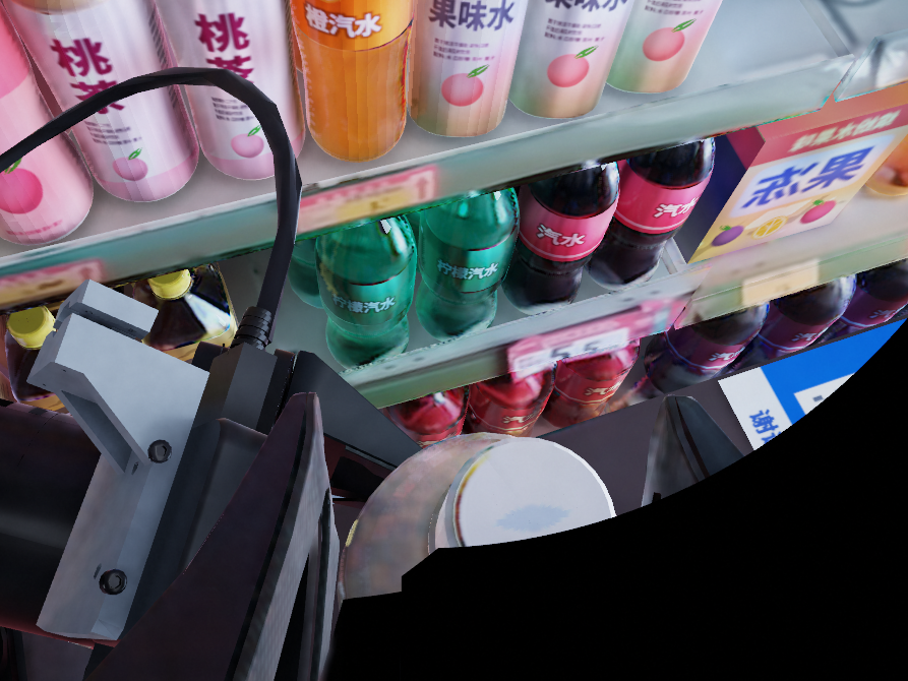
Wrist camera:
Is the point at (78, 200) further left than the gripper is? (Y/N)
Y
How far away from the fingertips is the point at (489, 454)? Spell it out.
four centimetres
Along the approach direction, how far is the point at (78, 200) past the fingertips? Spell it out.
thirty-three centimetres
